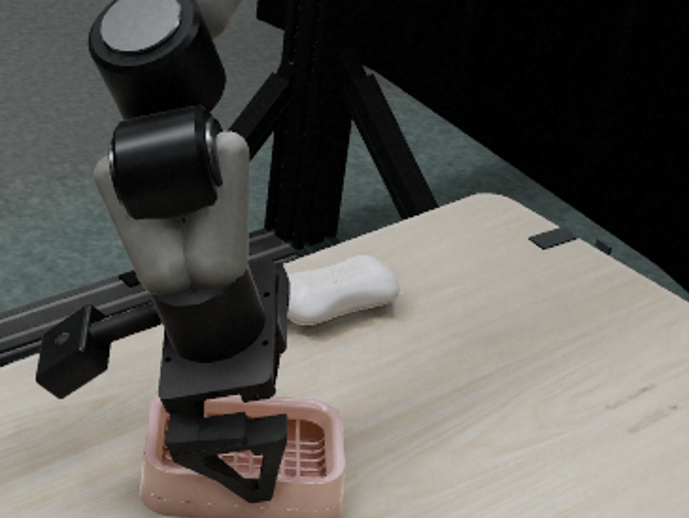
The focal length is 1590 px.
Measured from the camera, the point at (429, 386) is 1.09 m away.
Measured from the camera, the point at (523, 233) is 1.29 m away.
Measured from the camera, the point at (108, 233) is 2.42 m away.
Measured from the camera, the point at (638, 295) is 1.23 m away.
